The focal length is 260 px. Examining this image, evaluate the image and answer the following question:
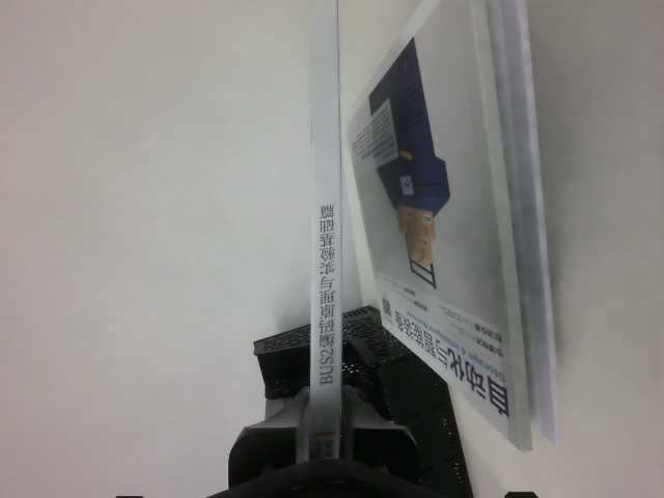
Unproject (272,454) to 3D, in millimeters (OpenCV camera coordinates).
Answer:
(-21, 73, 92)

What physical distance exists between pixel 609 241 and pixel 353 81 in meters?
0.383

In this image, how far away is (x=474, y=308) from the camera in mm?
179

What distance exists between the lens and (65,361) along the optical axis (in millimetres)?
501

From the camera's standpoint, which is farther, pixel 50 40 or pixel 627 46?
pixel 50 40

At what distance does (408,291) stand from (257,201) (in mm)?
357

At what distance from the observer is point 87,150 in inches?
16.27

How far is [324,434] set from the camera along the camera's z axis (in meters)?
0.114

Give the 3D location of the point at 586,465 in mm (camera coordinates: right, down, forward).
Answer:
(193, 164, 198)

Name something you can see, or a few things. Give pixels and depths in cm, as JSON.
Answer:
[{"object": "white book", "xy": [419, 98], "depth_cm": 18.1}]

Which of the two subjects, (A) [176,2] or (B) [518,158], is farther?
(A) [176,2]

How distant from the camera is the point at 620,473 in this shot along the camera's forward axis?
0.176 metres

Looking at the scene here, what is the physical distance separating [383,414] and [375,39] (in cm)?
49.1

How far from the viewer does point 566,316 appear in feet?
0.605

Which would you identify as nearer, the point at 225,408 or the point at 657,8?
the point at 657,8

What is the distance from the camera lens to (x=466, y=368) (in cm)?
20.4

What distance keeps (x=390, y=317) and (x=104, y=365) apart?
58.4 cm

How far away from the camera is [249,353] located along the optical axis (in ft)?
2.011
